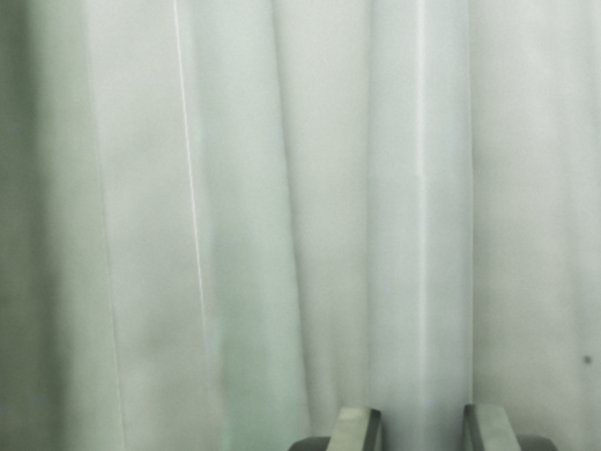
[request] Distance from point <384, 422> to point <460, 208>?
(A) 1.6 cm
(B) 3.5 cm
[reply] B
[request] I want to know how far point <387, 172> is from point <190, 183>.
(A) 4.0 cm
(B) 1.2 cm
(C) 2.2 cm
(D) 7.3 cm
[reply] A
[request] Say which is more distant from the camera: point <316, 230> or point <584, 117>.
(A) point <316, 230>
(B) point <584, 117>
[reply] A
